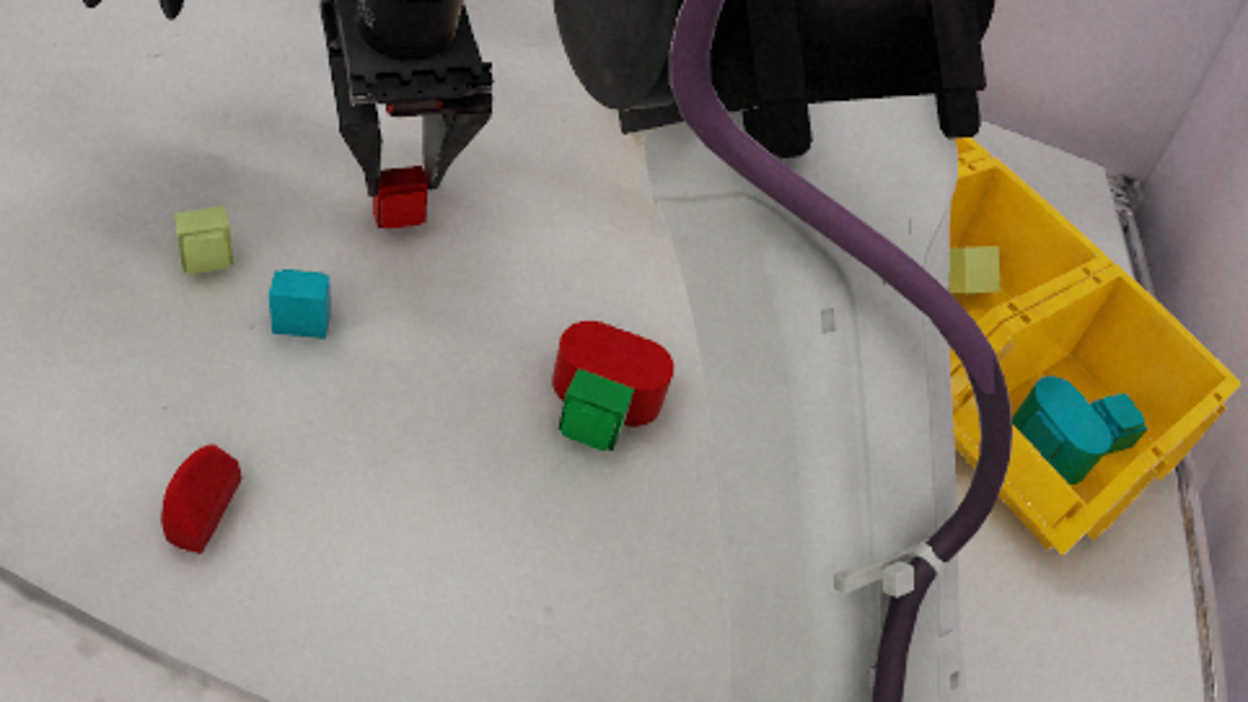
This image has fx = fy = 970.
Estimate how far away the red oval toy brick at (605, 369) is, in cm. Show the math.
Actual span: about 6.2 cm
Edge pixels: (557, 350), (665, 393)
Span in pixels = sqrt((665 - 557)^2 + (393 - 350)^2) = 116 px
Depth = focal length * actual span / span in pixels = 970 * 6.2 / 116 = 51.8 cm
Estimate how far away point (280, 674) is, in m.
0.389
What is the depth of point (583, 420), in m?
0.499
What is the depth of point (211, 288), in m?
0.544
